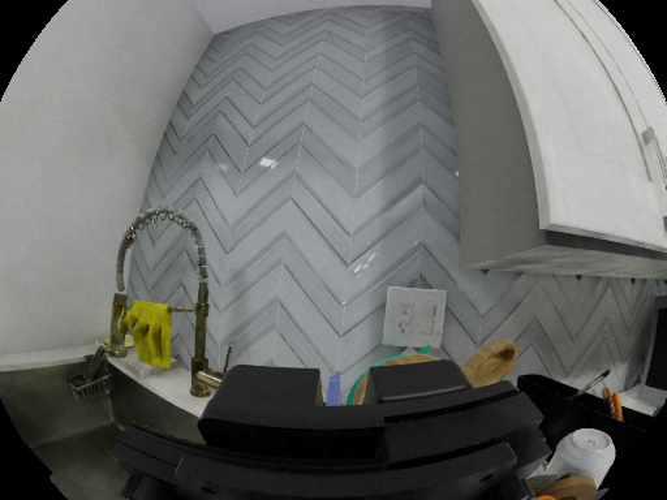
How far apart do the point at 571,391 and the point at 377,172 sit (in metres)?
0.573

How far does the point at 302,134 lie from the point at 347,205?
8.90 inches

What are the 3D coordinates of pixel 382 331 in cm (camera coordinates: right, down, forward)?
(10.0, 16.7, 49.0)

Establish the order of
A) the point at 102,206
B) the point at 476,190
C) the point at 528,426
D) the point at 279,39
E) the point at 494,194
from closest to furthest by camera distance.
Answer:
1. the point at 528,426
2. the point at 494,194
3. the point at 476,190
4. the point at 102,206
5. the point at 279,39

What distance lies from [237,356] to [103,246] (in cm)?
53.3

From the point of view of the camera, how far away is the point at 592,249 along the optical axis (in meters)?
0.166

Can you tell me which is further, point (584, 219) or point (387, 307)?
point (387, 307)

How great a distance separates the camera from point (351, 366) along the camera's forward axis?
1.610ft

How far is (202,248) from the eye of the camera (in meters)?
0.489

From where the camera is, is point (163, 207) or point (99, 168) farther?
point (99, 168)

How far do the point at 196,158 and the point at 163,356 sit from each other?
0.558 metres

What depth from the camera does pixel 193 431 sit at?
387mm

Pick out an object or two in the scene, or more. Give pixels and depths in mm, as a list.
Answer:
- faucet hose (197, 233): 481 mm
- yellow rubber glove (143, 324): 360 mm
- sink caddy (81, 380): 363 mm
- cabinet door (610, 184): 144 mm

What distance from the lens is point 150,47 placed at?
491mm

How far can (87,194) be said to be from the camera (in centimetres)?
45.0

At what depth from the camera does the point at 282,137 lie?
0.597 m

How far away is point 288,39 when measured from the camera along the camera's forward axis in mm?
667

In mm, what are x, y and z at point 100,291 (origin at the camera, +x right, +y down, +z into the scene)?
(-710, 125, 528)
